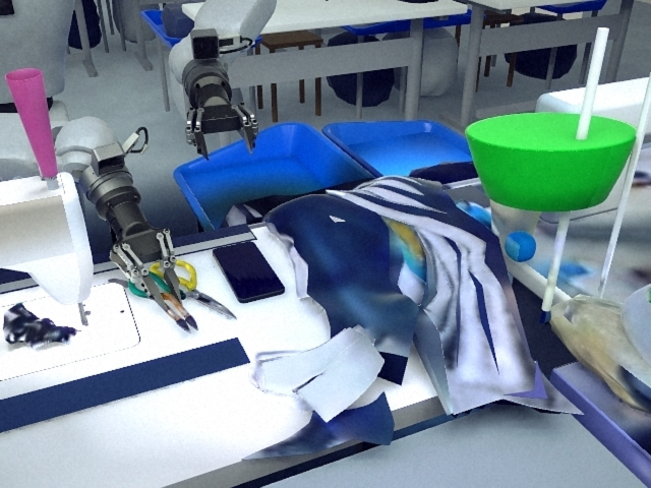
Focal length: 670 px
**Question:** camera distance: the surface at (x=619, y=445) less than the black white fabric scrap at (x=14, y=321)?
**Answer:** Yes

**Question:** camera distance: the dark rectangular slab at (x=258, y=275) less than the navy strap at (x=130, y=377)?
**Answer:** No

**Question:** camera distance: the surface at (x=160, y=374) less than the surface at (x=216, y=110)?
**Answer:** Yes

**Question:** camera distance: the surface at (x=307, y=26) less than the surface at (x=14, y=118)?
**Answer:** No

